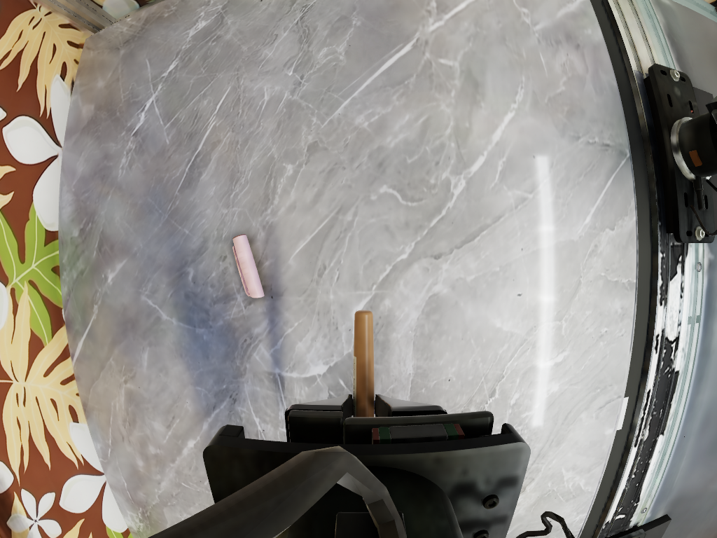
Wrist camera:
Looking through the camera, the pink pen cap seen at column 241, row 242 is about 29.5 cm away.
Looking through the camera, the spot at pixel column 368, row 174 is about 29.3 cm away.
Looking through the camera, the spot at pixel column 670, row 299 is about 26.7 cm away.
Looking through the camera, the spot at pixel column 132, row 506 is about 36.0 cm away.
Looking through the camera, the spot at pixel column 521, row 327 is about 28.8 cm away.
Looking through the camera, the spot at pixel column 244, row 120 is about 30.0 cm away.
